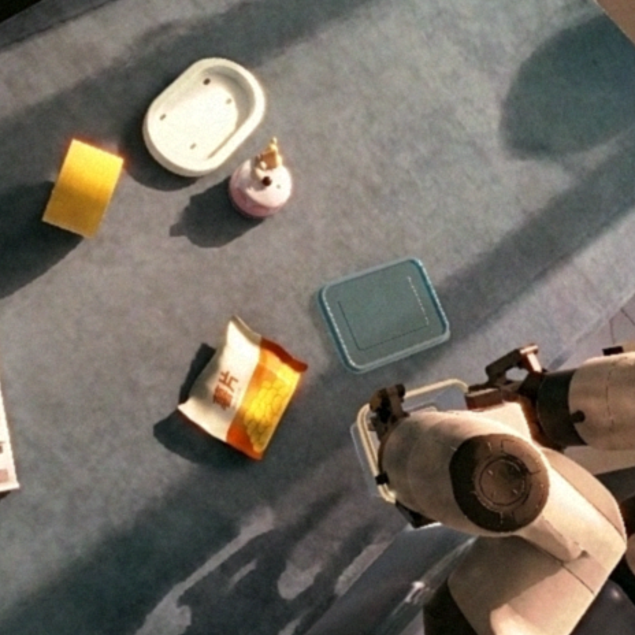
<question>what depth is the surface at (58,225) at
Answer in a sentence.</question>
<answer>As far as I can tell, the surface at (58,225) is 104.8 cm from the camera.</answer>
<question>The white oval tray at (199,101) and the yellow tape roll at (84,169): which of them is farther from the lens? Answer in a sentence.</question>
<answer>For the white oval tray at (199,101) versus the yellow tape roll at (84,169), the deeper object is the white oval tray.</answer>
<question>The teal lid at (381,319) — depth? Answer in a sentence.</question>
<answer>The camera depth at the teal lid at (381,319) is 119.6 cm.</answer>
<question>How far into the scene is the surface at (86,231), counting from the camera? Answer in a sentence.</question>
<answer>Along the camera's viewing axis, the surface at (86,231) is 104.6 cm out.</answer>
